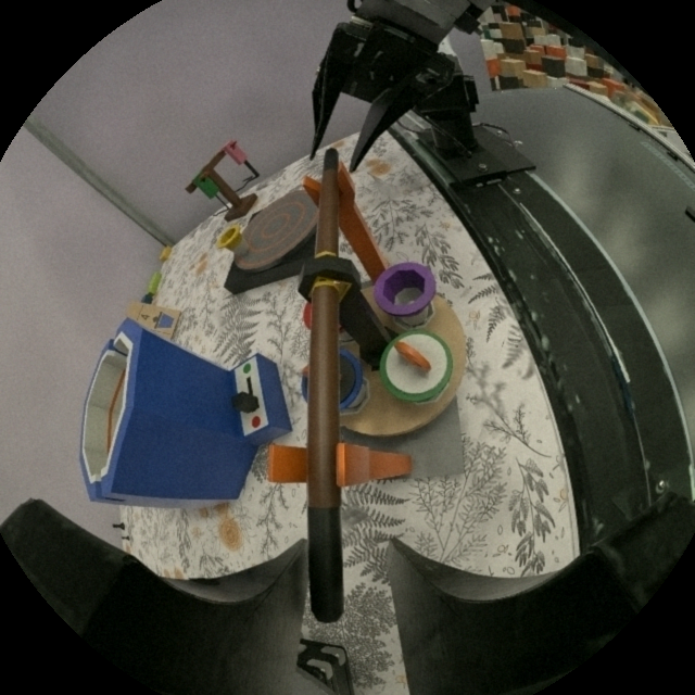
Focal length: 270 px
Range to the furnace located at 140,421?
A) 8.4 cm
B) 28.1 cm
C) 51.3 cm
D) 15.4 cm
D) 15.4 cm
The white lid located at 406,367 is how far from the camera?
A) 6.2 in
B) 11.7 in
A) 6.2 in
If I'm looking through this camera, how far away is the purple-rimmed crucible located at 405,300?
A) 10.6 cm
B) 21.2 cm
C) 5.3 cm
B) 21.2 cm
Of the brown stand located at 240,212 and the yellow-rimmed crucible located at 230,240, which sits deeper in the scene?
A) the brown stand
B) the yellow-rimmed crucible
A) the brown stand
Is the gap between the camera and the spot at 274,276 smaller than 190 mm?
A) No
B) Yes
A) No
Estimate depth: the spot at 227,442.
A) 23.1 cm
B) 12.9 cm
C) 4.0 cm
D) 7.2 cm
A) 23.1 cm
